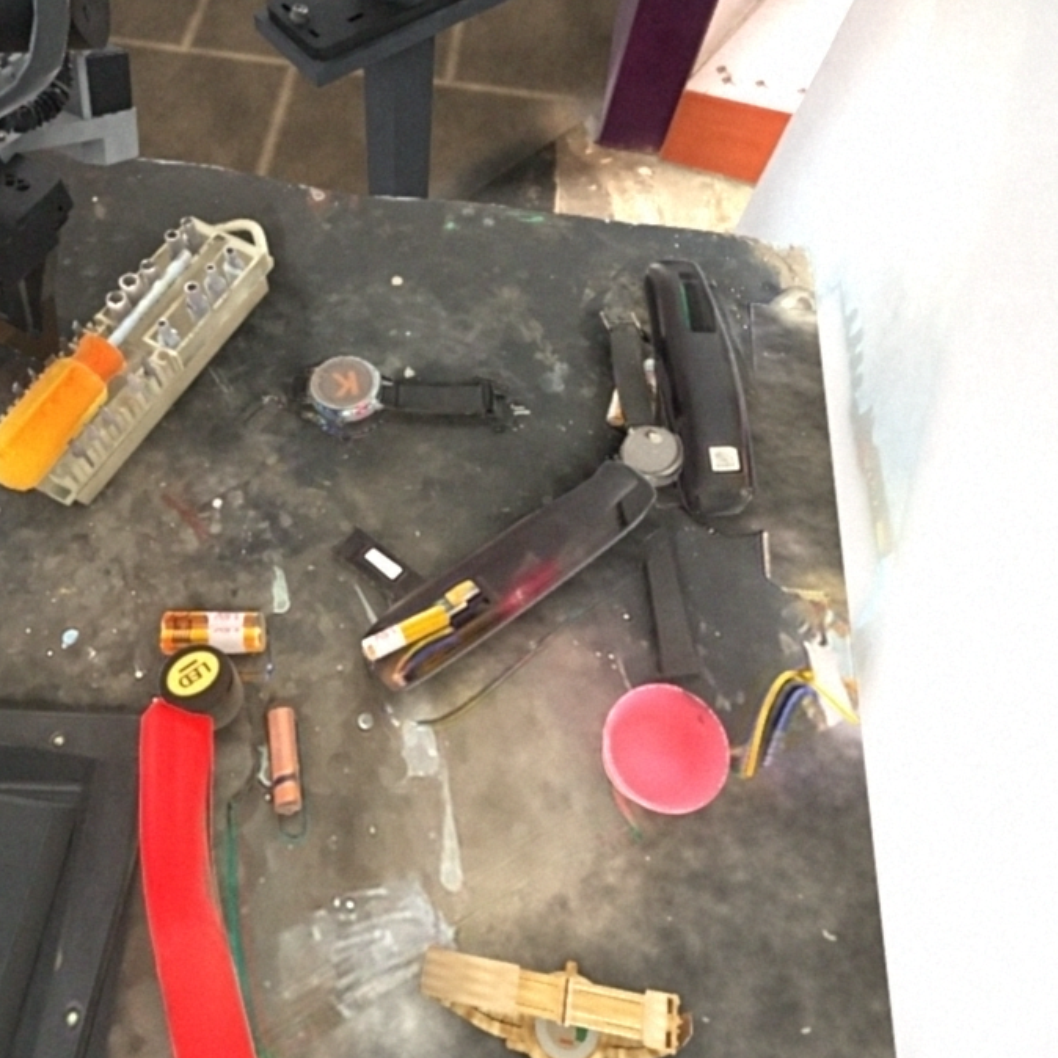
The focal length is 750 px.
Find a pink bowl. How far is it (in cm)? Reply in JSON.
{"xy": [666, 721], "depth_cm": 37.7}
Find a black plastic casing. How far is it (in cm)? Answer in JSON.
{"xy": [705, 487], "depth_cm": 41.2}
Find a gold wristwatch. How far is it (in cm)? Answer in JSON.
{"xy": [594, 1016], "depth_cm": 30.0}
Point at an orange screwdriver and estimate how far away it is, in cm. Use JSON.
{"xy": [62, 402], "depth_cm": 38.1}
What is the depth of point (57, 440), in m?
0.381
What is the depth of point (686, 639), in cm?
39.4
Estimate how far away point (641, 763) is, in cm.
36.9
